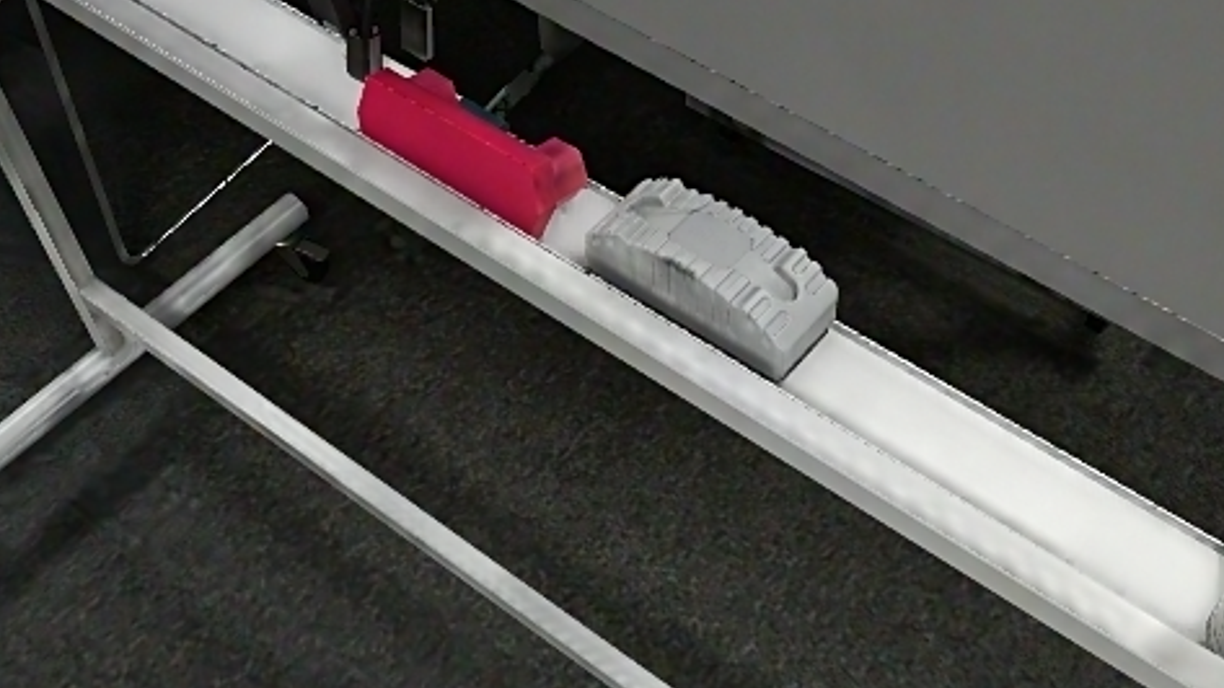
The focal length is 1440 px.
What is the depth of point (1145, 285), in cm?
53.7
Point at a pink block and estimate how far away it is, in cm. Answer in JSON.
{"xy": [459, 135], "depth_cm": 84.1}
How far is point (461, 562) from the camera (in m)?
1.265
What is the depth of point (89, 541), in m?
1.539
